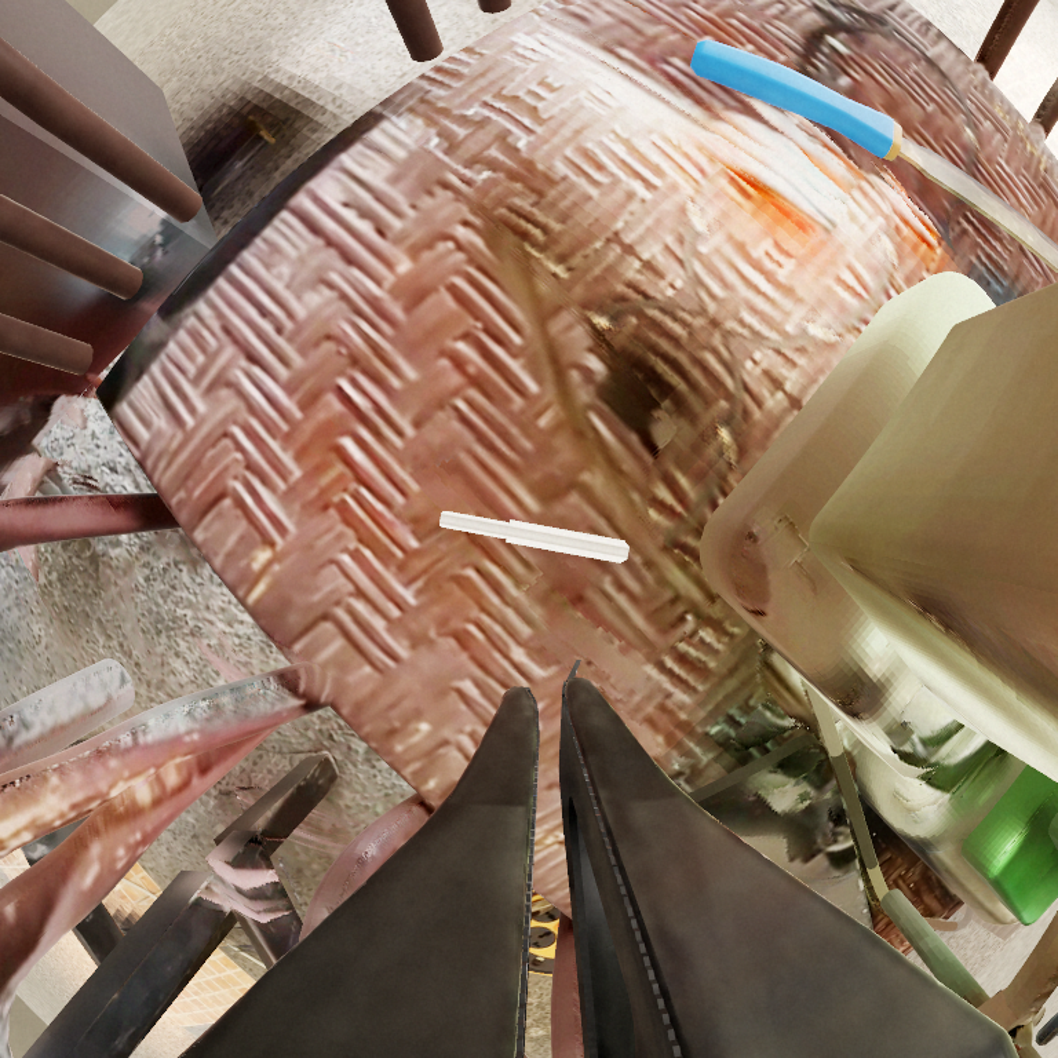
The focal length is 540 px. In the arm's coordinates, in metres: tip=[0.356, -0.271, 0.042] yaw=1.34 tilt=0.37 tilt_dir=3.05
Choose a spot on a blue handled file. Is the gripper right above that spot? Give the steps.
Blue handled file: at (774, 83)
Going straight down, the gripper lands at: (554, 592)
Gap right in the picture ~ 0.096 m
Gap up in the picture ~ 0.211 m
Picture right, in the arm's axes = (cos(yaw), sin(yaw)) = (cos(1.34), sin(1.34)) = (0.229, 0.973)
Picture up, in the arm's axes = (-sin(yaw), cos(yaw)) = (-0.973, 0.229)
Move = gap right * picture right + gap up * picture up = 0.096 * (0.229, 0.973) + 0.211 * (-0.973, 0.229) = (-0.183, 0.142) m
Target = tip + move = (0.356, -0.271) + (-0.183, 0.142) = (0.173, -0.129) m
Length of the move = sqrt((-0.183)**2 + 0.142**2) = 0.232 m
Lined up (within 0.02 m)? 0.232 >= 0.02, so no
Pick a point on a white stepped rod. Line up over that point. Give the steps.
White stepped rod: at (513, 529)
Going straight down, the gripper lands at: (554, 592)
Gap right in the picture ~ -0.014 m
Gap up in the picture ~ 0.023 m
Picture right, in the arm's axes = (cos(yaw), sin(yaw)) = (cos(1.34), sin(1.34)) = (0.229, 0.973)
Picture up, in the arm's axes = (-sin(yaw), cos(yaw)) = (-0.973, 0.229)
Move = gap right * picture right + gap up * picture up = -0.014 * (0.229, 0.973) + 0.023 * (-0.973, 0.229) = (-0.026, -0.008) m
Target = tip + move = (0.356, -0.271) + (-0.026, -0.008) = (0.330, -0.279) m
Length of the move = sqrt((-0.026)**2 + (-0.008)**2) = 0.027 m
Lined up before moving (within 0.02 m)? 0.027 >= 0.02, so no
